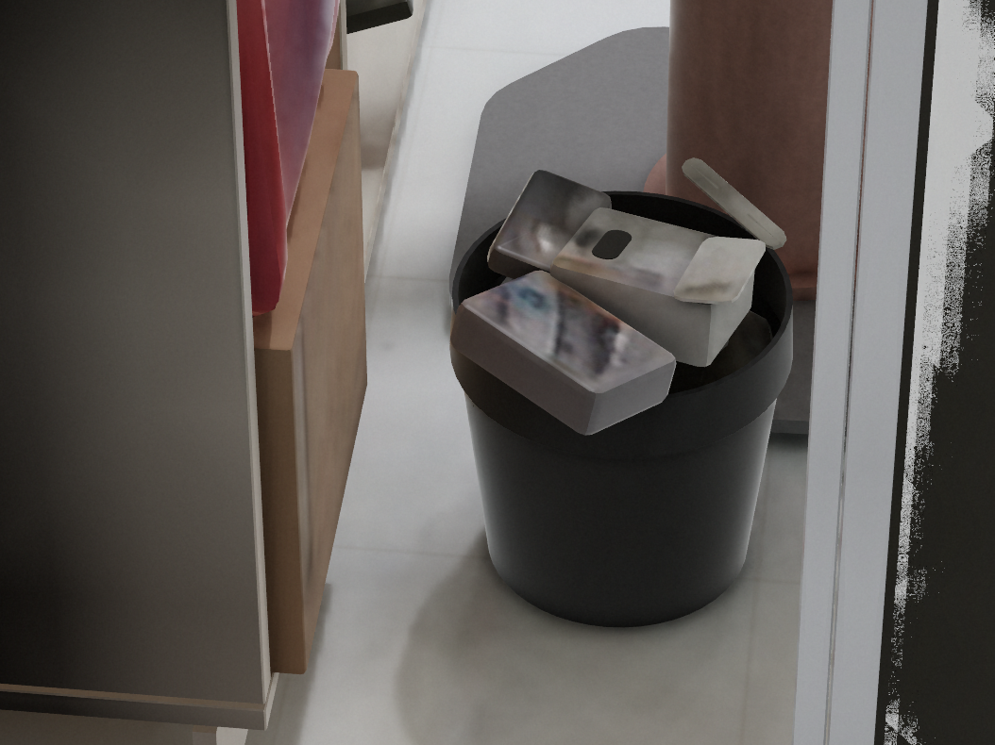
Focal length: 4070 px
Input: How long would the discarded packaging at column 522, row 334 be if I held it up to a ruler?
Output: 0.4 feet.
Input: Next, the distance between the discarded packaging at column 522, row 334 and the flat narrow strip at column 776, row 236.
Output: 0.7 feet.
